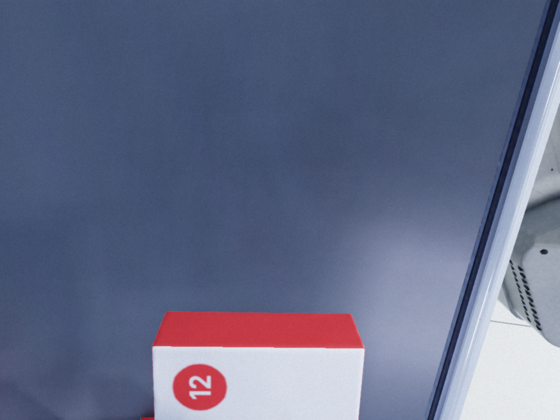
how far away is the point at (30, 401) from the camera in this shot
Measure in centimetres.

Close to 18 cm.

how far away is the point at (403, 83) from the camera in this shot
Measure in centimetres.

Close to 15 cm.

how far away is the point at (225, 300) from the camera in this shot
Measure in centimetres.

Close to 17 cm.

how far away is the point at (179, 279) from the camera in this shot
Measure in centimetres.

Close to 17 cm.

